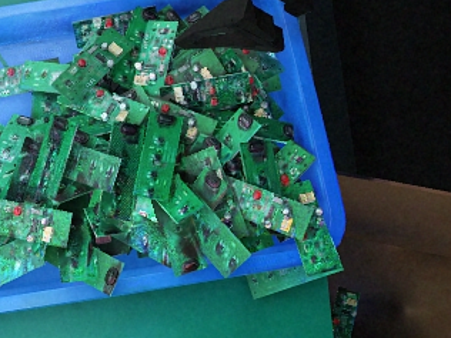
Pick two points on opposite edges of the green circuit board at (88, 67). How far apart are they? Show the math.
Actual size ≈ 7.3 cm
Edges: (62, 94), (122, 35)
Apparent size = √((122 - 62)² + (94 - 35)²) = 84 px
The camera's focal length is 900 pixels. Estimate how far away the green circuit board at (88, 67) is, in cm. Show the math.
Distance from the camera = focal length × actual size / apparent size = 900 × 7.3 / 84 = 78.2 cm
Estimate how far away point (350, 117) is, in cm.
125.3
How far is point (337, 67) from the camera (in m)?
1.310
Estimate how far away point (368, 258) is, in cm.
111.7
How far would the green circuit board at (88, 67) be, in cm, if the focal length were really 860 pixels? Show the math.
Distance from the camera = focal length × actual size / apparent size = 860 × 7.3 / 84 = 74.7 cm
